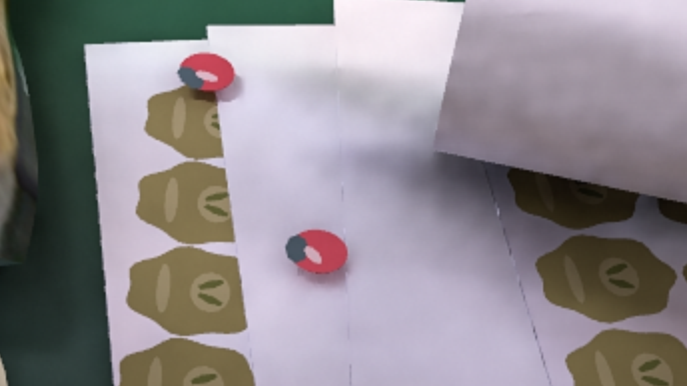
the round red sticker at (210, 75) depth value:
777 mm.
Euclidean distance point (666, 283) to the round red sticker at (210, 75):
159 mm.
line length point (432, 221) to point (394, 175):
22 mm.
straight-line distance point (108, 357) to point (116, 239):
45 mm.
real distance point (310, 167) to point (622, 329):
111 mm.
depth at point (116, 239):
727 mm.
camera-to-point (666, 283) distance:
736 mm.
